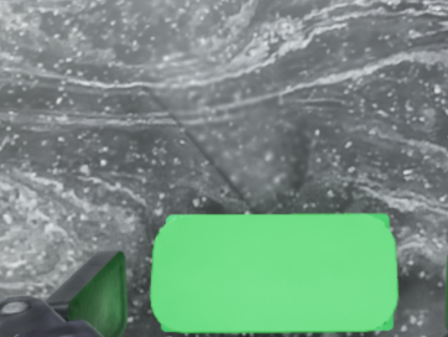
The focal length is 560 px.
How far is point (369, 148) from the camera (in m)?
0.181
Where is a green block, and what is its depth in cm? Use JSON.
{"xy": [328, 254], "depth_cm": 13.6}
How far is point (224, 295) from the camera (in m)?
0.133
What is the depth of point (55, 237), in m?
0.174
